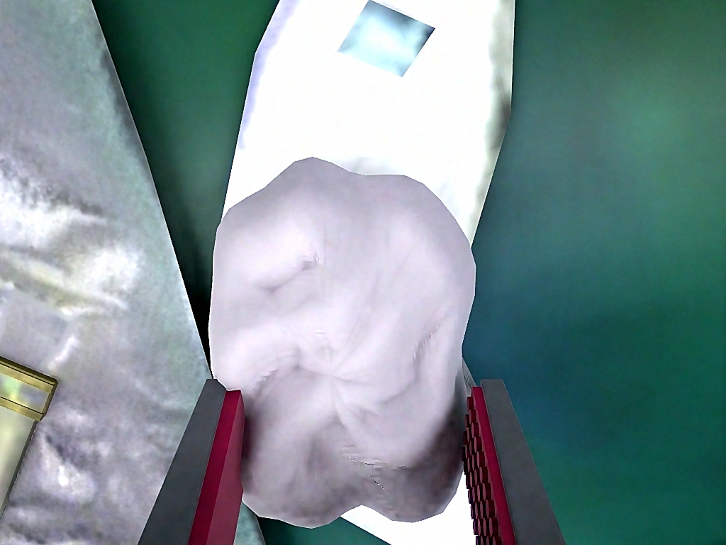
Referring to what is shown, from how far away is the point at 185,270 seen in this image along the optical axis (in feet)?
0.641

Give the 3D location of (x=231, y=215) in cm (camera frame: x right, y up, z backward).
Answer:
(-3.0, 1.3, -15.5)

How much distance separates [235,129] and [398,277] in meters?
0.075

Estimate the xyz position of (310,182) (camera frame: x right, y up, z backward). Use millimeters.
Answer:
(-11, 19, -143)

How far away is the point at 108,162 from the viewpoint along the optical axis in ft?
0.568

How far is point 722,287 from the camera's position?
19.4 centimetres

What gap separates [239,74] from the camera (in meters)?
0.183

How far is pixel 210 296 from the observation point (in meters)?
0.197

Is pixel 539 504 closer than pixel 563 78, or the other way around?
pixel 539 504

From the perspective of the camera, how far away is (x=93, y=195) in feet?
0.574

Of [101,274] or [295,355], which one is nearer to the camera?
[295,355]

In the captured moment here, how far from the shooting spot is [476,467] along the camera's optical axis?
13.7cm

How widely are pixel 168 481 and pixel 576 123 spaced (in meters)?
0.136

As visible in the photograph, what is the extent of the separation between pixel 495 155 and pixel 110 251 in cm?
10.5

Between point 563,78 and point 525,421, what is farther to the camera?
point 525,421

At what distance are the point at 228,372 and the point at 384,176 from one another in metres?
0.055

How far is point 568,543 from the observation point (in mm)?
212
